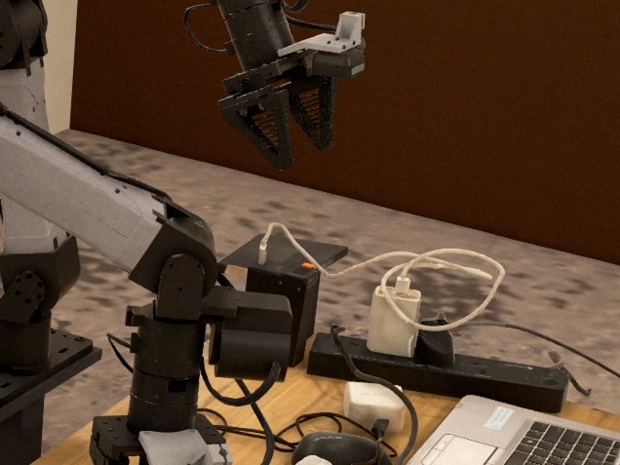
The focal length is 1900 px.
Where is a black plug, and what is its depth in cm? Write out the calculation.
Location: (434, 354)
Edges: (415, 348), (453, 348)
Size in pixels = 453 − 415 = 38 px
Actual size ≈ 4.3 cm
Distance from the camera = focal length × actual size ÷ size in pixels = 1900 × 4.3 ÷ 38 = 215.0 cm
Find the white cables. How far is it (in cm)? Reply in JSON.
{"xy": [428, 328], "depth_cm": 206.6}
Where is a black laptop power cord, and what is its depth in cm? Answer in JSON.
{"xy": [337, 329], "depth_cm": 215.6}
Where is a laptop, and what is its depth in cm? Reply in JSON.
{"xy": [475, 436], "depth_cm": 200.1}
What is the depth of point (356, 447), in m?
1.91
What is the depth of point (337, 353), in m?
2.12
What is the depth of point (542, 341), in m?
2.83
